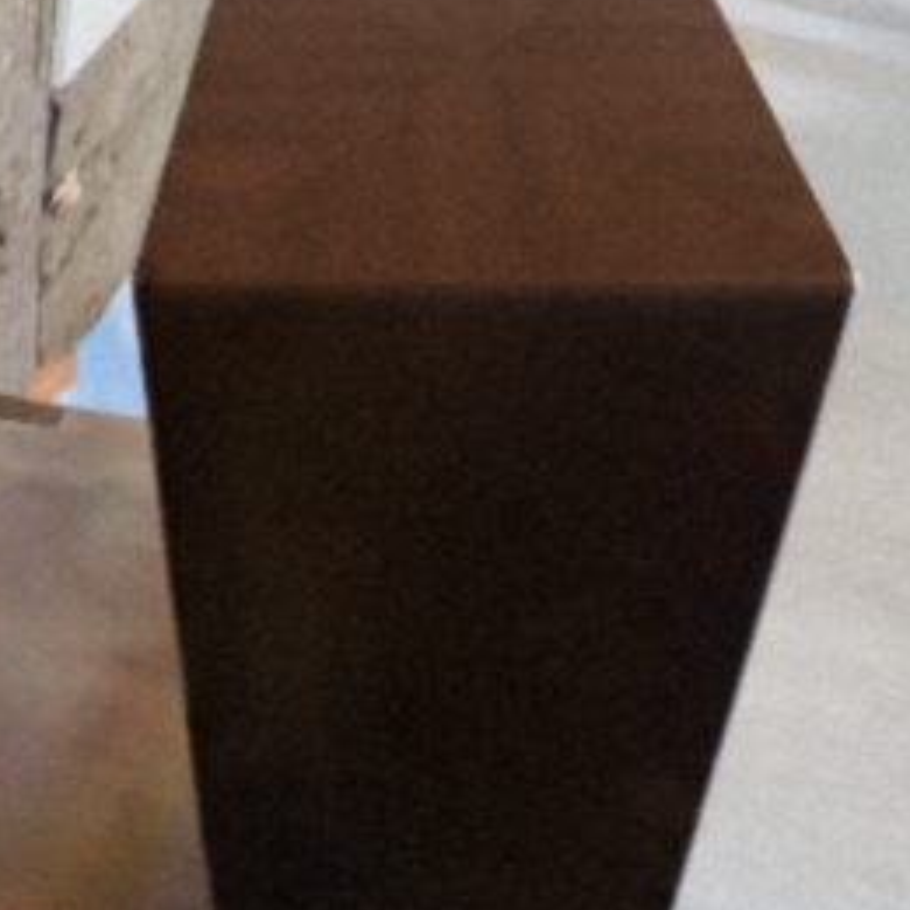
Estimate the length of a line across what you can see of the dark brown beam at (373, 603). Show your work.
True span ≈ 4.2 cm
Endpoints: (164, 544), (734, 707)
Apparent span = √((734 - 164)² + (707 - 544)²) = 593 px
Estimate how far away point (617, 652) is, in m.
0.087
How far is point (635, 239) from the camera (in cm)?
7.1
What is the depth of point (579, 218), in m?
0.073
